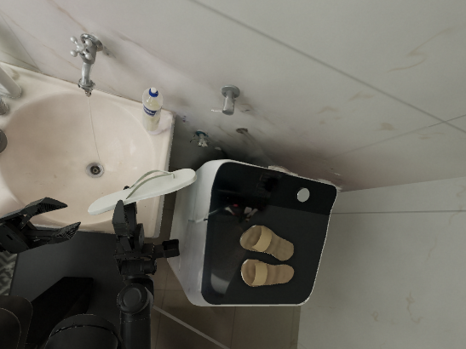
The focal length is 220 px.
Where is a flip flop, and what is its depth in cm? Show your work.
Pixel: (158, 186)
Edge pixels: (93, 201), (195, 171)
Size in the image = sqrt((195 - 93)^2 + (201 - 171)^2) = 106 px
True size: about 26.5 cm
Depth = focal length * true size / size in the image = 220 * 26.5 / 106 = 55.0 cm
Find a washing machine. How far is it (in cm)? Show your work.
Pixel: (223, 271)
Edge pixels: (253, 304), (270, 205)
Size in the image = sqrt((270 - 253)^2 + (304 - 205)^2) = 100 px
True size: about 43.1 cm
Depth = focal length * true size / size in the image = 220 * 43.1 / 100 = 94.8 cm
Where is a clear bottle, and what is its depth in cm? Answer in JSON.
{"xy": [149, 108], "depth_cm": 66.9}
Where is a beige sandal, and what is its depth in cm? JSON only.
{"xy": [252, 271], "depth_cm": 89.9}
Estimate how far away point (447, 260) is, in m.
1.144
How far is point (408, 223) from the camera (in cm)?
133.9
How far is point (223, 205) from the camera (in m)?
0.852
